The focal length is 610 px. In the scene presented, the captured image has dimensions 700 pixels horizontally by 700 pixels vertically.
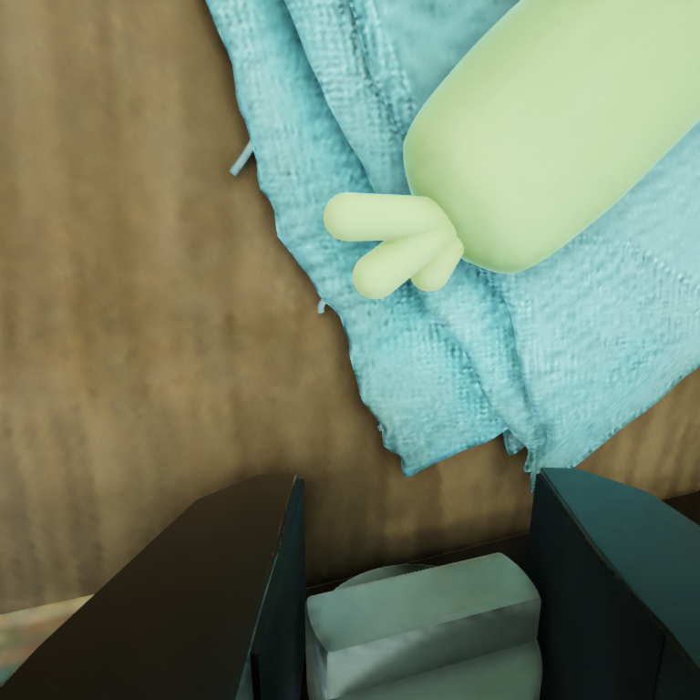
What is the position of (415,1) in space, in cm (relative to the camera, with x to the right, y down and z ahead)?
(0.7, -3.6, 6.2)

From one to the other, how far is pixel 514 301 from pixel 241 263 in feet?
0.115

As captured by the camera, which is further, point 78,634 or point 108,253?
point 108,253

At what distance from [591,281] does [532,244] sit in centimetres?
2.8

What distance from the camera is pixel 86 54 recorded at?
0.203ft

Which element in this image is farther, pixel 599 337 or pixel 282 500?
pixel 599 337

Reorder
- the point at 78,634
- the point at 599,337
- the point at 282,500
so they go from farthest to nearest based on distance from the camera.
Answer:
the point at 599,337 → the point at 282,500 → the point at 78,634

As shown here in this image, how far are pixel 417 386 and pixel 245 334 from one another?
24 mm

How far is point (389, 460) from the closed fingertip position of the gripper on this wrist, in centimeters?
1.7

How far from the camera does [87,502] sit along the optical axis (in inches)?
3.04

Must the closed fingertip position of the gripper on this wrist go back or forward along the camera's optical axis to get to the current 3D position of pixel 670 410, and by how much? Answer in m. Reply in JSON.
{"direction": "forward", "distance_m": 0.032}

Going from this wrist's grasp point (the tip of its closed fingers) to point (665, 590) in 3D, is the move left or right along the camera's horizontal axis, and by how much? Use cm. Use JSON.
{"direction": "right", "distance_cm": 1.7}

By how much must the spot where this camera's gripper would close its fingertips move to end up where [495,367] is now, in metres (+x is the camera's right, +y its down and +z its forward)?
(0.012, -0.023, 0.008)

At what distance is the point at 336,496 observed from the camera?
0.090m

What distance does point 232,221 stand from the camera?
0.072m

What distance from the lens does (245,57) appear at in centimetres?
6.4

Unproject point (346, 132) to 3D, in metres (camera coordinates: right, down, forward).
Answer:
(0.000, -0.024, 0.066)

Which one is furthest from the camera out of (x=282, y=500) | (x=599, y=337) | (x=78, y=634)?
(x=599, y=337)

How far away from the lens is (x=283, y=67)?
0.066 meters

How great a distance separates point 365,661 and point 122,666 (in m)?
0.029

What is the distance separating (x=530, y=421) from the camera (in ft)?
0.295

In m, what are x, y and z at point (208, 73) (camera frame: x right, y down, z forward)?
(-0.015, -0.030, 0.066)

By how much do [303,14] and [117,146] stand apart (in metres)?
0.024

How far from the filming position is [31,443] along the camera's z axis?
0.072m

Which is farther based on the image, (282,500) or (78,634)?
(282,500)

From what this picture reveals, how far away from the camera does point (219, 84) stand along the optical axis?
0.067m
